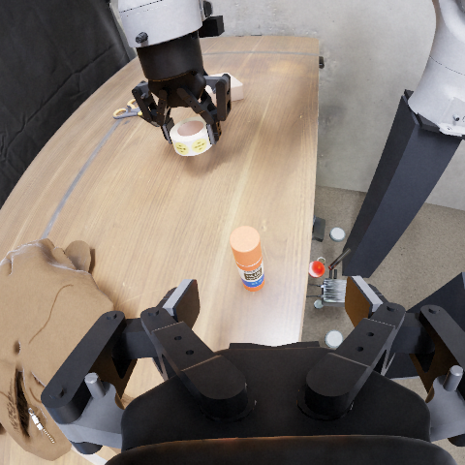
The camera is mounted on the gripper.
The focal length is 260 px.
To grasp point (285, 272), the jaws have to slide right.
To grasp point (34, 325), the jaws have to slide left.
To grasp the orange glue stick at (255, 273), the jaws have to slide left.
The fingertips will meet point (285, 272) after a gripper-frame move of 1.9 cm to the right, 5.2 cm down and 16.0 cm forward.
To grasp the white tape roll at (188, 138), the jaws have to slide left.
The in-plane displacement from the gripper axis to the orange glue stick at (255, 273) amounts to 1.5 cm to the left and 3.2 cm down.
